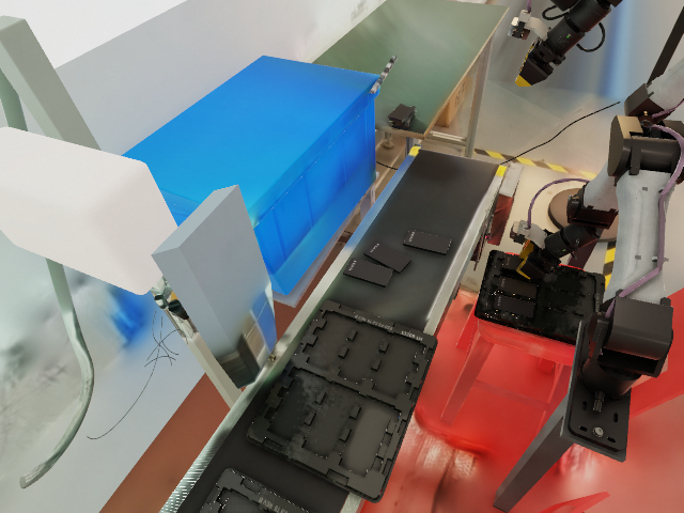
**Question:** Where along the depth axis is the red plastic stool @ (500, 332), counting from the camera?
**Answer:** ~995 mm

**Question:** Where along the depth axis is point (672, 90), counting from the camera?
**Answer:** ~851 mm

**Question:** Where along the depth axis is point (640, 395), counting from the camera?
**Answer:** ~1082 mm

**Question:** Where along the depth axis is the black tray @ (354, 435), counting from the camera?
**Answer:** ~631 mm

